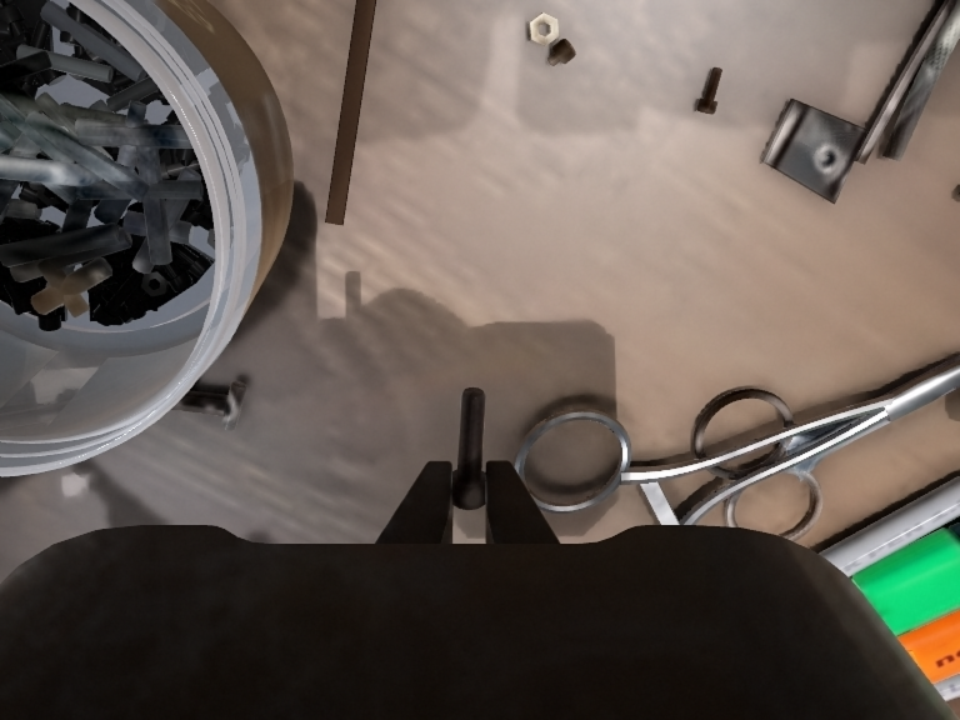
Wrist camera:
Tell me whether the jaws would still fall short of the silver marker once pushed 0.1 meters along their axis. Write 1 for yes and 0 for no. 0
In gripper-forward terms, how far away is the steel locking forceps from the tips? Approx. 0.096 meters.
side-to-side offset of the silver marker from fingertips 0.129 meters to the right.
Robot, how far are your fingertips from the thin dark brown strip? The thin dark brown strip is 0.111 meters away.
